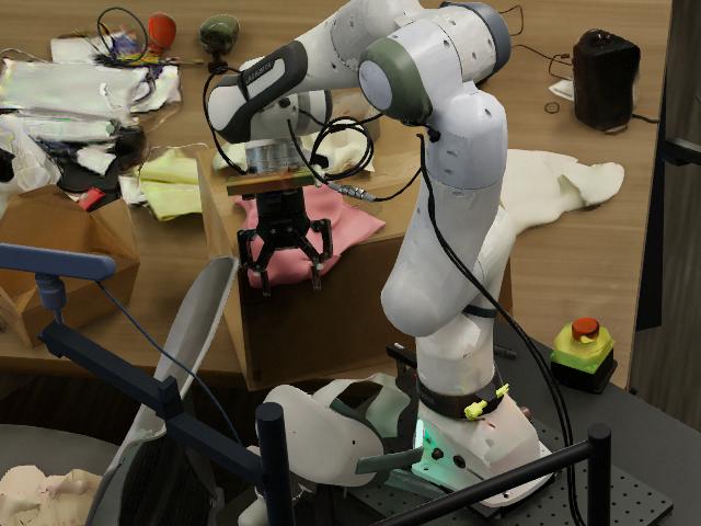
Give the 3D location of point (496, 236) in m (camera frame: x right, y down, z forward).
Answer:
(0.204, -0.037, 3.431)

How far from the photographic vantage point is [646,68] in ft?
15.398

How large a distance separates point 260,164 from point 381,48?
0.499 metres

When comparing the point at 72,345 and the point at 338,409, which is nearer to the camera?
the point at 72,345

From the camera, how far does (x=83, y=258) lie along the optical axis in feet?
10.415

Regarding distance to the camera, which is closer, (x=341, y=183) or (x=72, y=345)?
(x=72, y=345)

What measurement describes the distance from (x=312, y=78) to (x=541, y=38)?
1476 mm

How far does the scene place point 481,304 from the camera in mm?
3465

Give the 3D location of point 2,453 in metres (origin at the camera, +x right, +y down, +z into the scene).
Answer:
(-0.591, 0.323, 4.175)

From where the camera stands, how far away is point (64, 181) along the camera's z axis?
4500mm

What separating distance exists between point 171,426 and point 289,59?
57.8 cm

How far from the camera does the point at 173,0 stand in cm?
498.3

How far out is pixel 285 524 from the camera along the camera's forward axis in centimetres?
308.0

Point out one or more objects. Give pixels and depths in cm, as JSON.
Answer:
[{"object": "yellow cloth", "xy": [167, 162], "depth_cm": 446.2}, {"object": "large dark block", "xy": [612, 67], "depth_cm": 451.9}]

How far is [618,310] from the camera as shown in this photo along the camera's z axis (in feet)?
13.632

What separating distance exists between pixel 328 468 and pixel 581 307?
2.966 feet

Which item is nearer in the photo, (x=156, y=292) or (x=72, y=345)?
(x=72, y=345)

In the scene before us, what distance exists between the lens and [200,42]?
4830mm
